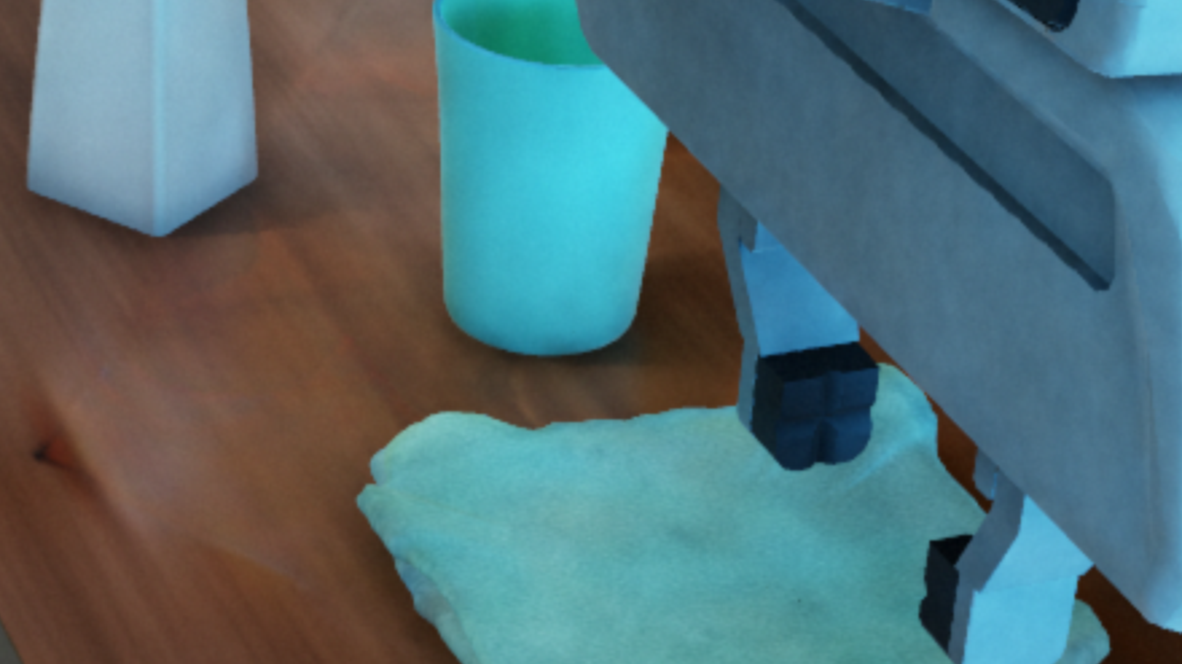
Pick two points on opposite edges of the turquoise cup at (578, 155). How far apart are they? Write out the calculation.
Actual size ≈ 4.3 cm
Edges: (441, 161), (663, 152)
Apparent size = √((663 - 441)² + (161 - 152)²) = 222 px
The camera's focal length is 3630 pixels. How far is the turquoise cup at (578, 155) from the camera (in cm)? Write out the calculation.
Distance = focal length × actual size / apparent size = 3630 × 4.3 / 222 = 70.3 cm
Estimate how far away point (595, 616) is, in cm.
62.2
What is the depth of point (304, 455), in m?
0.68
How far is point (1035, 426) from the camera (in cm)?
49.1
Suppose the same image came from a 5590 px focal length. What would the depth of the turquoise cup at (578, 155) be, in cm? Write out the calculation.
Distance = focal length × actual size / apparent size = 5590 × 4.3 / 222 = 108.3 cm
